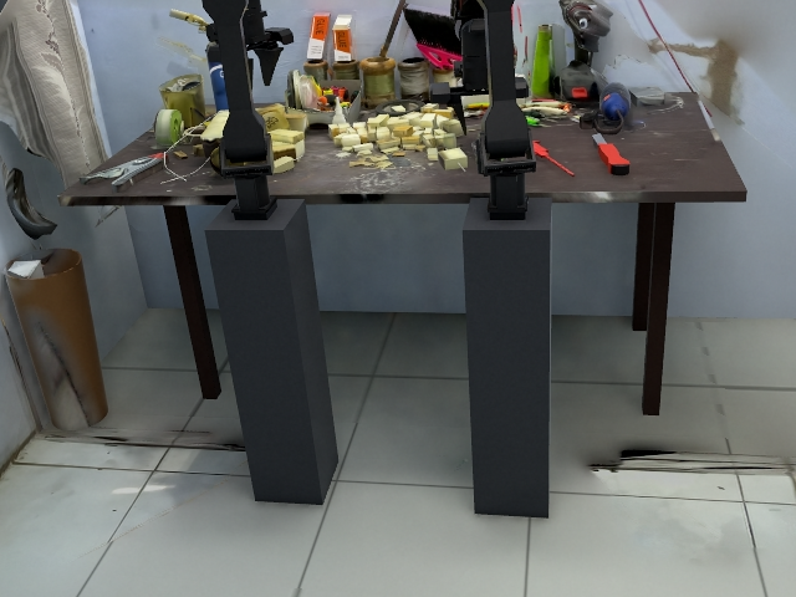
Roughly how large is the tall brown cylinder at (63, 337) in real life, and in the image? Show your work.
Actual span ≈ 42.1 cm
Edges: (38, 250), (89, 427)
Apparent span = sqrt((89 - 38)^2 + (427 - 250)^2) = 184 px
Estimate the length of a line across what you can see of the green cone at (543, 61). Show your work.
Actual span ≈ 16.4 cm
Edges: (543, 24), (543, 99)
Apparent span = 99 - 24 = 75 px
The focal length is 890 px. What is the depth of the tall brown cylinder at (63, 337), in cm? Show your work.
Distance = focal length * actual span / apparent span = 890 * 42.1 / 184 = 203.6 cm
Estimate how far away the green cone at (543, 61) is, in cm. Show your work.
Distance = focal length * actual span / apparent span = 890 * 16.4 / 75 = 194.6 cm
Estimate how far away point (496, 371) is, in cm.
155.2
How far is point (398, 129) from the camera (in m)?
1.846
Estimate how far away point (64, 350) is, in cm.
195.5
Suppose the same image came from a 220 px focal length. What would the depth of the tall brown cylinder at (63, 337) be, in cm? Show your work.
Distance = focal length * actual span / apparent span = 220 * 42.1 / 184 = 50.3 cm
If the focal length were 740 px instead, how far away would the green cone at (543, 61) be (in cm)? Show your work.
Distance = focal length * actual span / apparent span = 740 * 16.4 / 75 = 161.8 cm
